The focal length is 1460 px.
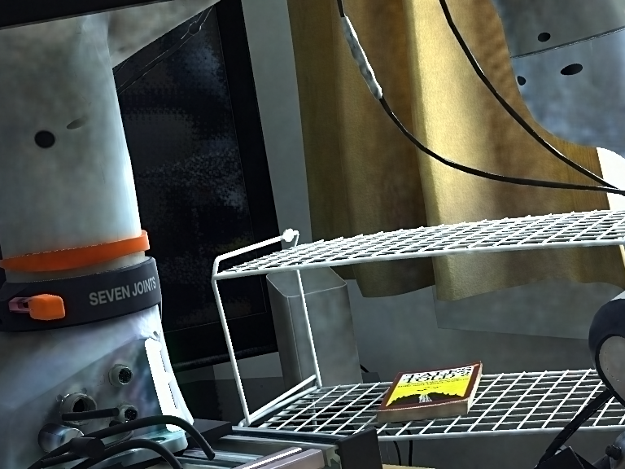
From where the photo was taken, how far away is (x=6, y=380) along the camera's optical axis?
42.24 inches

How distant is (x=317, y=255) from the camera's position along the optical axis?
5.485ft

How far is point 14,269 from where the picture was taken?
1114 millimetres

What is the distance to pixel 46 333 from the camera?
3.587ft

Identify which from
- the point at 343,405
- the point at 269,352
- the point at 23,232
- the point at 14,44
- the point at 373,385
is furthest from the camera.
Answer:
the point at 269,352

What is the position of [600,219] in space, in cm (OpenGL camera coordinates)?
(32.0, 1.7, -162.2)

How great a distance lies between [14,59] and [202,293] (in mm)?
1299

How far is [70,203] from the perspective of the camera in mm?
1097

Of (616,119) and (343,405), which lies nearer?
(616,119)

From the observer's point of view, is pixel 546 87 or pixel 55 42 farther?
pixel 546 87

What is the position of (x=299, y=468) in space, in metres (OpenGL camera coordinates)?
(-0.009, -0.164, -1.029)

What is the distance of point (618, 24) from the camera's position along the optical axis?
1.13m

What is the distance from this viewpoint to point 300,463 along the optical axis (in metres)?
1.03

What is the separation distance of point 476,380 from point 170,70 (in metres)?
0.81

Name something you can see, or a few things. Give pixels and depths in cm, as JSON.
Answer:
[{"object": "book", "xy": [432, 401], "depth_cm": 162.6}, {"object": "white wire shelf rack", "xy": [557, 374], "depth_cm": 175.3}]

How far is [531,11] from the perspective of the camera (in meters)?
1.13

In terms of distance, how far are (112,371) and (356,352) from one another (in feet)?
3.70

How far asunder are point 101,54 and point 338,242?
0.73m
